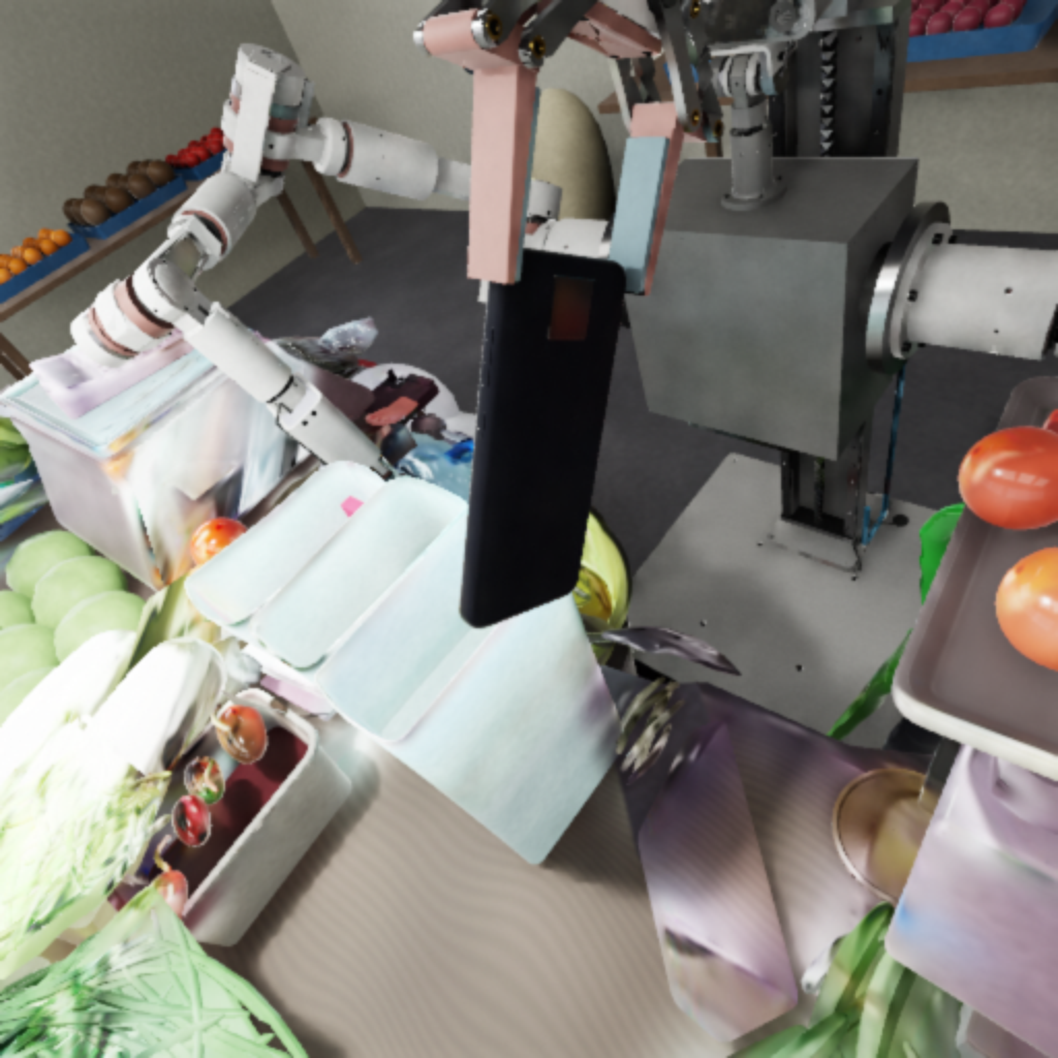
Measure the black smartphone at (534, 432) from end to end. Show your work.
Actual size ≈ 15.8 cm
Edges: (507, 619), (562, 252)
Apparent size = sqrt((562 - 507)^2 + (619 - 252)^2) = 371 px
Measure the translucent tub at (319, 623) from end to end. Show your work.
Actual size ≈ 16.1 cm
Edges: (277, 658), (433, 483)
Apparent size = sqrt((433 - 277)^2 + (658 - 483)^2) = 234 px
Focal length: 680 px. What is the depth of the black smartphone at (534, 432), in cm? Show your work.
Depth = focal length * actual size / apparent size = 680 * 15.8 / 371 = 29.0 cm
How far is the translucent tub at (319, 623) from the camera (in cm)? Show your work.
Depth = focal length * actual size / apparent size = 680 * 16.1 / 234 = 46.8 cm
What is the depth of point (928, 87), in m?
1.739
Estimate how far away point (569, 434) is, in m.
0.299
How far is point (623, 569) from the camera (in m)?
0.741
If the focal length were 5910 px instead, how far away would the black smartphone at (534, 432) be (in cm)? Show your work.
Depth = focal length * actual size / apparent size = 5910 * 15.8 / 371 = 251.7 cm
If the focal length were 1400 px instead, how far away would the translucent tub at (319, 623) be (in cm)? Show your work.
Depth = focal length * actual size / apparent size = 1400 * 16.1 / 234 = 96.3 cm
